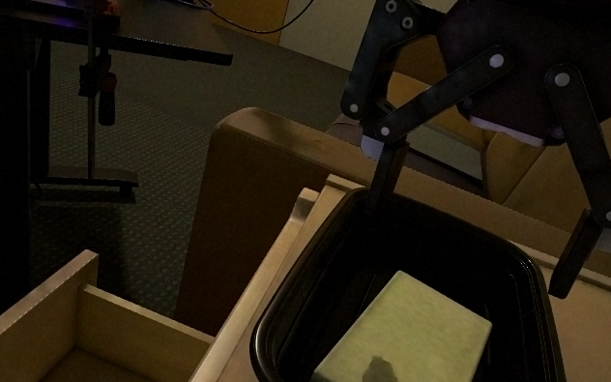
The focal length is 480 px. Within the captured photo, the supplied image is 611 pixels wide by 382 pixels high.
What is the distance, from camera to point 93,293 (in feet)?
1.826

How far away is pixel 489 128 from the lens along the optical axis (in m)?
0.203

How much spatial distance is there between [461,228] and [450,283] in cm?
4.3

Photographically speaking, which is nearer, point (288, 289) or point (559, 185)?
point (288, 289)

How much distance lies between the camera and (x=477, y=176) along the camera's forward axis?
1379 mm

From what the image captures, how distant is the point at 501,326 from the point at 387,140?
0.555ft

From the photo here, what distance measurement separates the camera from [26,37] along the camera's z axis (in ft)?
2.163

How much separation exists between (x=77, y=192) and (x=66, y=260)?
0.341m

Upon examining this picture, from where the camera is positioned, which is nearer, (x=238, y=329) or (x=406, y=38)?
(x=406, y=38)

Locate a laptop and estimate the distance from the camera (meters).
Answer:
(455, 161), 1.415 meters

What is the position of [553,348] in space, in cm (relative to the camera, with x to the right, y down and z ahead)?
(13.3, 8.4, 25.4)

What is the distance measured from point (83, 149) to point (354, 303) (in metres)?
1.739

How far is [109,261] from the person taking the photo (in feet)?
4.350

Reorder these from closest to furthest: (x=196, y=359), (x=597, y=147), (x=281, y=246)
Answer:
(x=597, y=147)
(x=281, y=246)
(x=196, y=359)

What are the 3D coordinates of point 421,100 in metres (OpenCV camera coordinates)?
(0.051, -0.040, 0.207)

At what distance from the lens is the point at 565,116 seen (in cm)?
18.1

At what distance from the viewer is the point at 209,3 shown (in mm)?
979

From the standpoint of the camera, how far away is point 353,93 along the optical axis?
22.5cm
